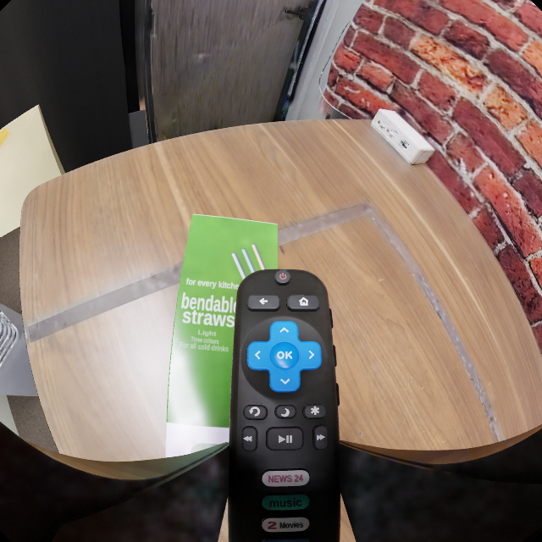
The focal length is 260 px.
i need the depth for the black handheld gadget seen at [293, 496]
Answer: ~6.5 cm
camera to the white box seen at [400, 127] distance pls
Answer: ~43.0 cm
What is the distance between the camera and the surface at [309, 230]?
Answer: ~30.5 cm
